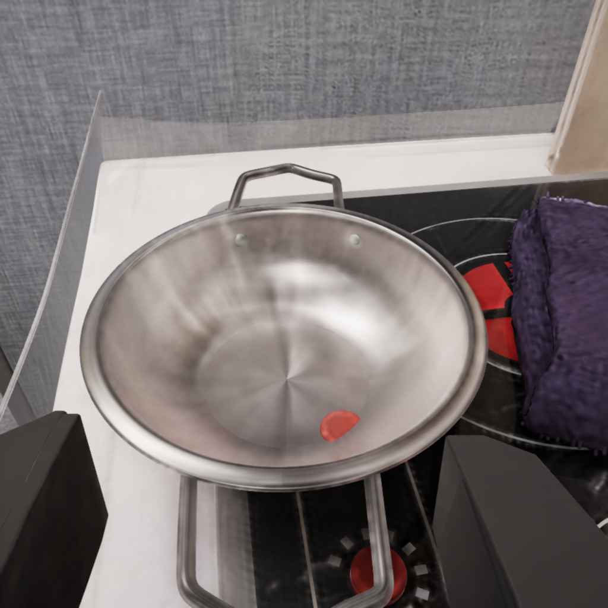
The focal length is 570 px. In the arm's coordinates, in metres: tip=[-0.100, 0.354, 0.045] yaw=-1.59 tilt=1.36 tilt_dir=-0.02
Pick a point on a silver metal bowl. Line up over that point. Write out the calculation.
Silver metal bowl: pixel (204, 317)
Where the gripper would land: (278, 598)
Error right in the picture ~ -0.025 m
Error up in the picture ~ 0.079 m
Picture right, in the arm's axes = (cos(yaw), sin(yaw)) = (cos(-1.59), sin(-1.59)) = (-0.019, -1.000)
Picture up, in the arm's axes = (-sin(yaw), cos(yaw)) = (1.000, -0.019)
Move = error right * picture right + error up * picture up = -0.025 * (-0.019, -1.000) + 0.079 * (1.000, -0.019) = (0.079, 0.023) m
Goal = tip + move = (-0.100, 0.354) + (0.079, 0.023) = (-0.021, 0.377) m
Length of the move = sqrt(0.079**2 + 0.023**2) = 0.082 m
Lined up to begin with (within 0.02 m)? 0.082 >= 0.02, so no
